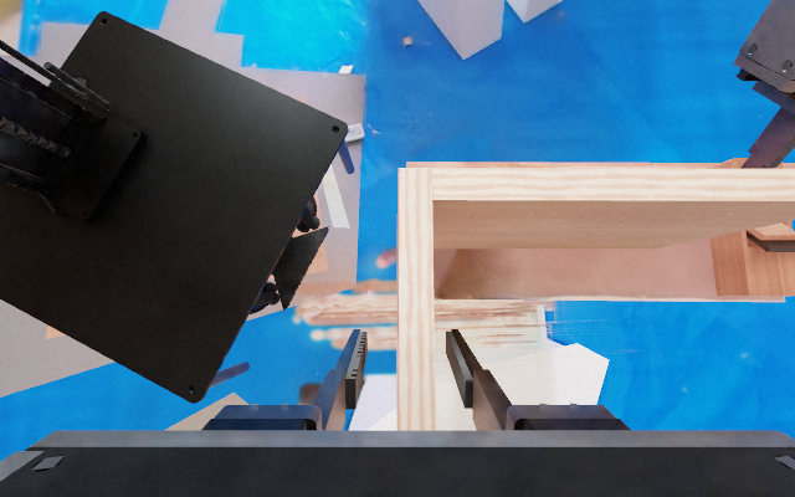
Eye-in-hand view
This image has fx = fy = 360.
How long is a straight line from the fingertips to the wooden structure @ (572, 273)? 181 mm
How long is a straight line from the fingertips to pixel (641, 246)? 221 mm
How long is a straight line from the fingertips to pixel (701, 285)? 270 mm
How long is a straight line from the fingertips to pixel (621, 286)? 212 mm
